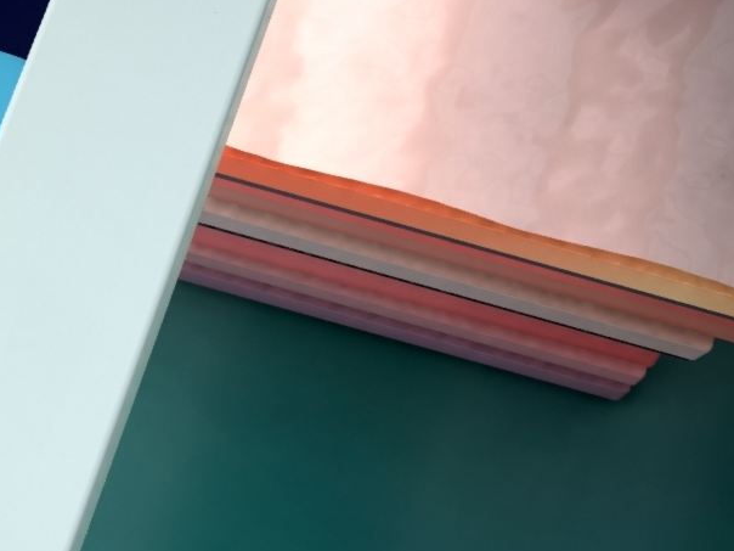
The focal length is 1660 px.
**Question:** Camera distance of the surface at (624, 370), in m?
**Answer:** 1.24

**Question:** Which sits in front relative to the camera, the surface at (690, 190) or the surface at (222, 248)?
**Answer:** surface at (690, 190)

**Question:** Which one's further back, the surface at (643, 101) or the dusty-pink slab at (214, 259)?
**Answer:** dusty-pink slab at (214, 259)

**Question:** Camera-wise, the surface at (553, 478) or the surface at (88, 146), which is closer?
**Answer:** surface at (88, 146)

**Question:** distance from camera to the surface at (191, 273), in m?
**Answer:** 1.25

